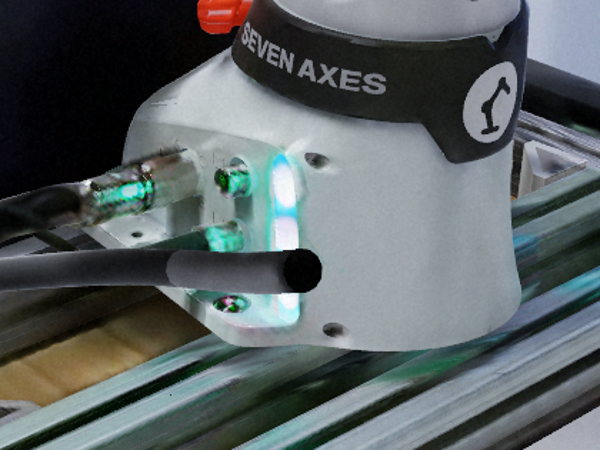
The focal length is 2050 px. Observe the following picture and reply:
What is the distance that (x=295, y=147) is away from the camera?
869 mm

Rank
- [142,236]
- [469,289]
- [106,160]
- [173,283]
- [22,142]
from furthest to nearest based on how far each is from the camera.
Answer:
[106,160] → [22,142] → [142,236] → [469,289] → [173,283]

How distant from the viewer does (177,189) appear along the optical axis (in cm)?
92.3

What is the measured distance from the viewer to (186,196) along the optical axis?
93.4cm

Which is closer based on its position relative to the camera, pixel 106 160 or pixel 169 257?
pixel 169 257

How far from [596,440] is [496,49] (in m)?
0.198

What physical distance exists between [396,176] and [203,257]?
0.614 m

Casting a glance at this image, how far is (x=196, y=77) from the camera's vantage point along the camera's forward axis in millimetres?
939

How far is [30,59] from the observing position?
1041mm

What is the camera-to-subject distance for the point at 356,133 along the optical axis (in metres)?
0.864

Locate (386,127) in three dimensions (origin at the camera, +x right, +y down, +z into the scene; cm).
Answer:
(3.6, -4.1, 86.2)

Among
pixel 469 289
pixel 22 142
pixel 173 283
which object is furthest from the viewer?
pixel 22 142

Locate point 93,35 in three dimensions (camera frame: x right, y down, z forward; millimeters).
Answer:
(-109, -100, 1075)

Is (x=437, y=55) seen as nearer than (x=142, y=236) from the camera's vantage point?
Yes

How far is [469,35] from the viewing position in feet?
2.803

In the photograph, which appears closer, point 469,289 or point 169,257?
point 169,257

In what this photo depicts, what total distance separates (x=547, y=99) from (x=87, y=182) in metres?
0.378

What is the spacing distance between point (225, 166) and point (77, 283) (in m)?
0.615

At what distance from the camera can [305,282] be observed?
0.778 ft

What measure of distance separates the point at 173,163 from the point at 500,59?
0.526 ft

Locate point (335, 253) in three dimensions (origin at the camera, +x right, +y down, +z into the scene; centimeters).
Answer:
(1.5, 1.2, 88.0)

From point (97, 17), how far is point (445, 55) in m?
0.283

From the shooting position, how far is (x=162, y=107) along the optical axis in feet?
3.111
